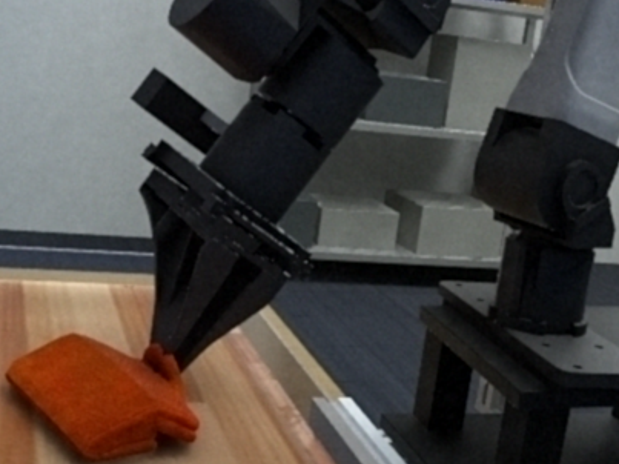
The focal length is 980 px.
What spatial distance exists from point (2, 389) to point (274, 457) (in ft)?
0.517

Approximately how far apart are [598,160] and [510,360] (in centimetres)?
14.4

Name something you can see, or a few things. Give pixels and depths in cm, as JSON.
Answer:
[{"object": "orange folded towel", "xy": [69, 387], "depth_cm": 49.4}]

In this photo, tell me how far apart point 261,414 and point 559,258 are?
238mm

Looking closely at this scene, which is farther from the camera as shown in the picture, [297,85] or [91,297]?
[91,297]

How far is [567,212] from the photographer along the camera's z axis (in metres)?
0.628

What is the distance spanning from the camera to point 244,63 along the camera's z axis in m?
0.522

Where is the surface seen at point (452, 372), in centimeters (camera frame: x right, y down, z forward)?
(10.9, 10.7, 74.4)

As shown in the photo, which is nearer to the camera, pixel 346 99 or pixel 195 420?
pixel 195 420

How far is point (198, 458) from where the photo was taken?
0.481 metres

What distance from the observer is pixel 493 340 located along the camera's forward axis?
2.258 feet

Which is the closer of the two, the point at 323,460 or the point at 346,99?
the point at 323,460

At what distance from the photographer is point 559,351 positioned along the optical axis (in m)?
0.633

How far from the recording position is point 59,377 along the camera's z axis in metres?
0.505

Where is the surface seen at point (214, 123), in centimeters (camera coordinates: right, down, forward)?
(-5.9, -6.7, 60.5)

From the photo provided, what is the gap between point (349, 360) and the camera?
2.456 m

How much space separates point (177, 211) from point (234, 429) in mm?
124

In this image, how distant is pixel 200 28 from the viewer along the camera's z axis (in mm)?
507
